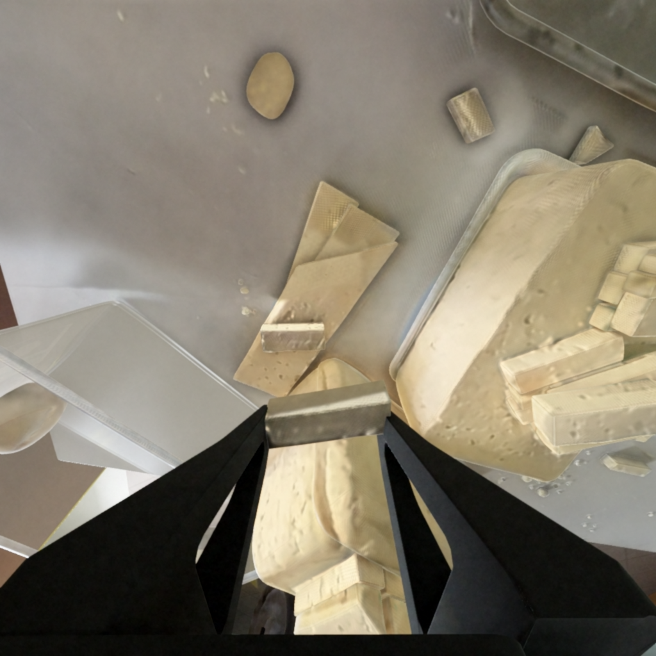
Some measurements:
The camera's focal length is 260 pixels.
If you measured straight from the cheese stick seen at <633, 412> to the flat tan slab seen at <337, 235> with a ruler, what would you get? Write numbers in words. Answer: Seventeen centimetres
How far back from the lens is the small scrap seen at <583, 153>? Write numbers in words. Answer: Sixteen centimetres
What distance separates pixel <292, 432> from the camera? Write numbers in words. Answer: Ten centimetres
